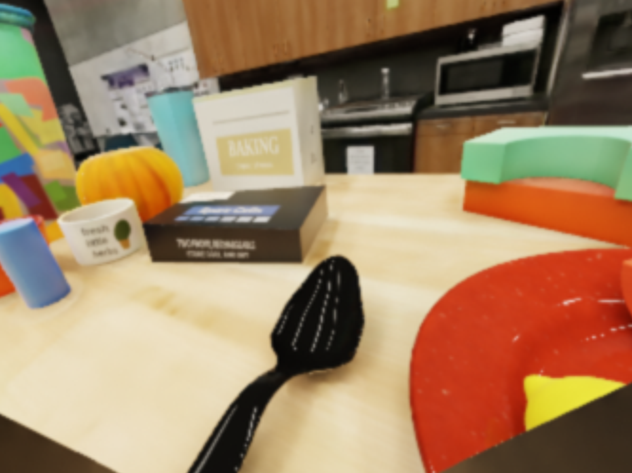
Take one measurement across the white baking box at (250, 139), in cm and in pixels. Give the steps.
True size ~ 18.9 cm
Endpoints: (203, 146), (320, 130)
Size in the image = sqrt((320 - 203)**2 + (146 - 130)**2) = 118 px
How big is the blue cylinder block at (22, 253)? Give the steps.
True size ~ 8.2 cm
Endpoints: (5, 222), (50, 305)
Size in the image = sqrt((50 - 5)**2 + (305 - 222)**2) = 94 px
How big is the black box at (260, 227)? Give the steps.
True size ~ 18.8 cm
Endpoints: (144, 235), (324, 223)
Size in the image = sqrt((324 - 144)**2 + (235 - 223)**2) = 180 px
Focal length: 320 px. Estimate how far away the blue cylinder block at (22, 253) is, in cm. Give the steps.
Depth = focal length * true size / size in the image = 320 * 8.2 / 94 = 27.9 cm
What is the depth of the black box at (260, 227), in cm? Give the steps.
Depth = focal length * true size / size in the image = 320 * 18.8 / 180 = 33.4 cm
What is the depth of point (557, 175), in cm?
28.1
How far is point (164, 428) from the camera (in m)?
0.16
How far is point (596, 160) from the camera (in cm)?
25.4
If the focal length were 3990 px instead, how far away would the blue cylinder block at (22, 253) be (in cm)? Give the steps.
Depth = focal length * true size / size in the image = 3990 * 8.2 / 94 = 348.1 cm
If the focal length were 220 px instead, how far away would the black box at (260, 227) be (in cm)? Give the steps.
Depth = focal length * true size / size in the image = 220 * 18.8 / 180 = 23.0 cm
